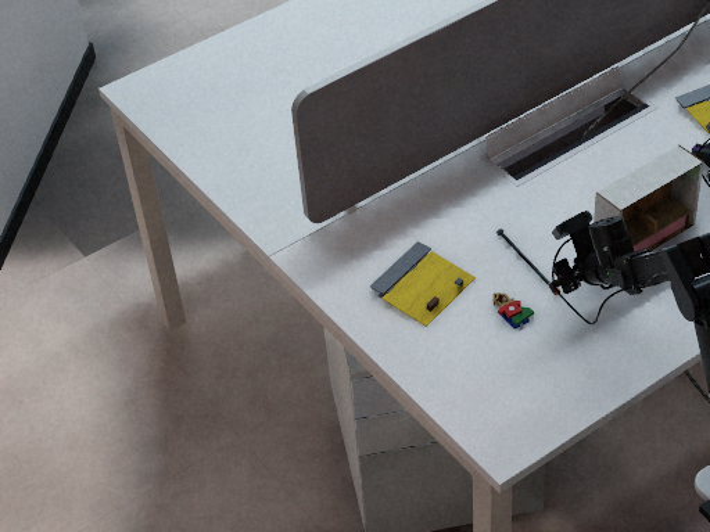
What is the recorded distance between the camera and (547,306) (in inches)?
103.10

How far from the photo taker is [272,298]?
146.71 inches

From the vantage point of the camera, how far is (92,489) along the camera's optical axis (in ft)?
10.898

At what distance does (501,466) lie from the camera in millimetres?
2368

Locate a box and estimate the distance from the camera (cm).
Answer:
(659, 172), 262.0 cm

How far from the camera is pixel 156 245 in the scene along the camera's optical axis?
11.347 ft

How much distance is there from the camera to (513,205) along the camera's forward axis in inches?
110.99

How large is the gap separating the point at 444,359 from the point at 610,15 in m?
0.903

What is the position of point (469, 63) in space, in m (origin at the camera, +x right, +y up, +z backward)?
(0.226, 0.401, -2.786)

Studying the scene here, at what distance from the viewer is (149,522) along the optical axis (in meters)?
3.244

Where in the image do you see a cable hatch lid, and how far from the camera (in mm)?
(527,130), 2954 mm

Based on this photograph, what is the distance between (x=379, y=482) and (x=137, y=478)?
678 mm

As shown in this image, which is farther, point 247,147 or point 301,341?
point 301,341

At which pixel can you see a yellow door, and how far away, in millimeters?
(401, 288), 2657 millimeters

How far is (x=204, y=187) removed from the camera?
9.578ft

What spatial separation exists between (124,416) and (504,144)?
120.5 centimetres

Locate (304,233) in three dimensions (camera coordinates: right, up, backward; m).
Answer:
(-0.100, 0.065, -2.802)

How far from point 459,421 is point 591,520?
33.99 inches

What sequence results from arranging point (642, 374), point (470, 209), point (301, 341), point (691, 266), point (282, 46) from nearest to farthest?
point (691, 266) < point (642, 374) < point (470, 209) < point (282, 46) < point (301, 341)

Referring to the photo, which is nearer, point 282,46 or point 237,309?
point 282,46
